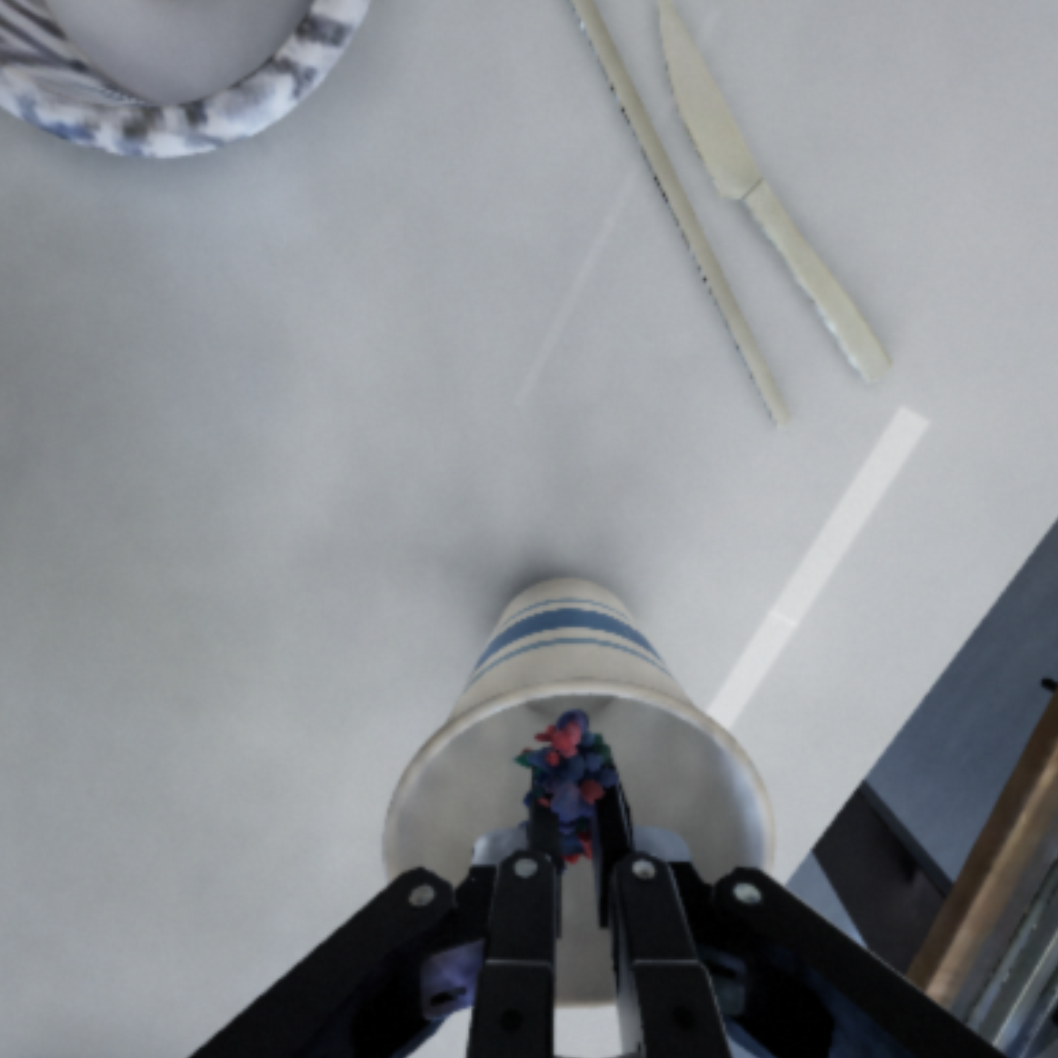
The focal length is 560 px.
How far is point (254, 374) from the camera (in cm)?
21.1
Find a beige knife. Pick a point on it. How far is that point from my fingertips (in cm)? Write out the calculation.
Where the fingertips would meet: at (573, 780), depth ≈ 15.5 cm
Beige knife: at (759, 200), depth ≈ 19.4 cm
Forward = object depth − fingertip depth = 19.4 − 15.5 = 3.9 cm
Right of the fingertips ≈ 6.6 cm
Down from the fingertips ≈ -18.3 cm
Total distance = √(forward² + right² + down²) = √(3.9² + 6.6² + (-18.3)²) = 19.8 cm
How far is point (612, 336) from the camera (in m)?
0.208
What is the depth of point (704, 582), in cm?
23.0
